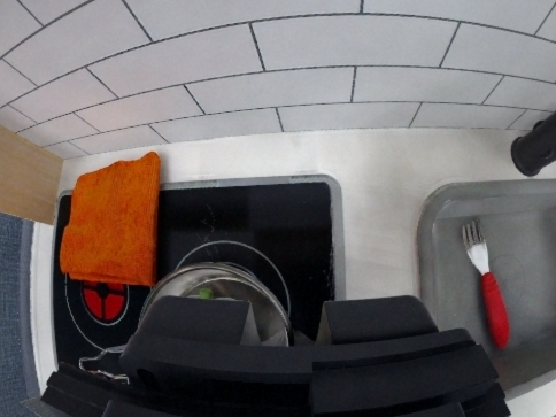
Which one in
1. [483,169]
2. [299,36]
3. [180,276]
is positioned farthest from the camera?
[483,169]

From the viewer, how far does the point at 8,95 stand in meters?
0.126

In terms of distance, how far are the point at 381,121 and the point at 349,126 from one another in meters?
0.025

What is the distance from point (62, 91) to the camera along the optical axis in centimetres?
13.7

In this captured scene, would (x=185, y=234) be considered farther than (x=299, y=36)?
Yes

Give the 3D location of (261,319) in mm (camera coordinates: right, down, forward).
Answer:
(-11, 71, 170)

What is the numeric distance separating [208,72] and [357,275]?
0.157 metres

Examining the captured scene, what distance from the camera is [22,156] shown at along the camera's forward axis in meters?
0.189

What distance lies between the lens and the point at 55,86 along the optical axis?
0.131 meters

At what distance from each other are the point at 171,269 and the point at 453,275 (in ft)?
0.806

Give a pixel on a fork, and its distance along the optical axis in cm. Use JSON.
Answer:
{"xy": [495, 313], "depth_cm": 19.7}

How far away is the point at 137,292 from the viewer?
0.651 feet

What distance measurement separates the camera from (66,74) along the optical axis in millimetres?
121

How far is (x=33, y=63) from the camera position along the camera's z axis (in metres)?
0.105

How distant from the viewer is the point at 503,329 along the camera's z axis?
0.192m

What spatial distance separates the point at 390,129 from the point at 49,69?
239 millimetres

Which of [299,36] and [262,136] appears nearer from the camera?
[299,36]

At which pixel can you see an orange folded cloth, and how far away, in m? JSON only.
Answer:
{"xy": [125, 249], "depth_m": 0.198}

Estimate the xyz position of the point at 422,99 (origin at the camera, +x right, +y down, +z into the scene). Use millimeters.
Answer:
(95, -71, 158)
